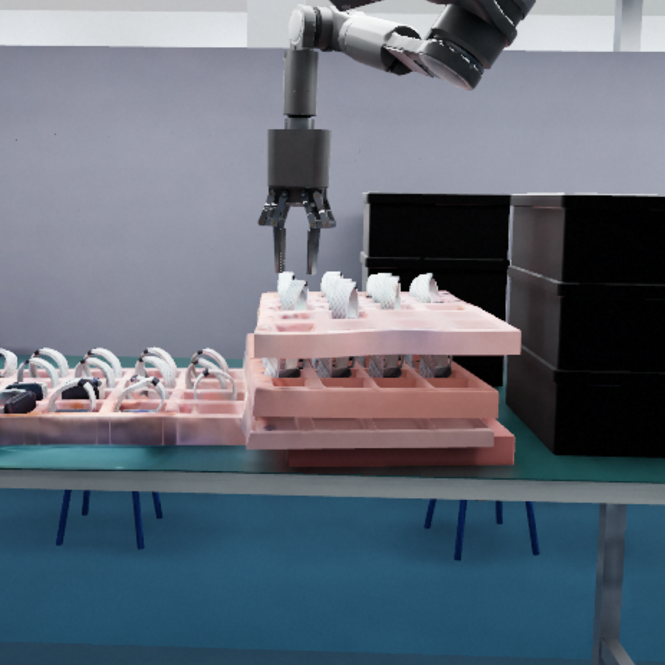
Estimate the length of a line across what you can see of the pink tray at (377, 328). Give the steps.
Real span ≈ 30.9 cm
Opposite edges: (257, 325), (509, 325)
Span in pixels = 509 - 257 = 252 px
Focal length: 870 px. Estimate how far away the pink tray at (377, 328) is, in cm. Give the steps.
Depth = focal length × real span / span in pixels = 870 × 30.9 / 252 = 106.7 cm
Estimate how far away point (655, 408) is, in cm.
112.1
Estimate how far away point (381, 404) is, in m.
1.025
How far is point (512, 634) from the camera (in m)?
2.150
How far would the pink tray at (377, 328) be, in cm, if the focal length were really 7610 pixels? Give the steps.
Depth = focal length × real span / span in pixels = 7610 × 30.9 / 252 = 933.1 cm
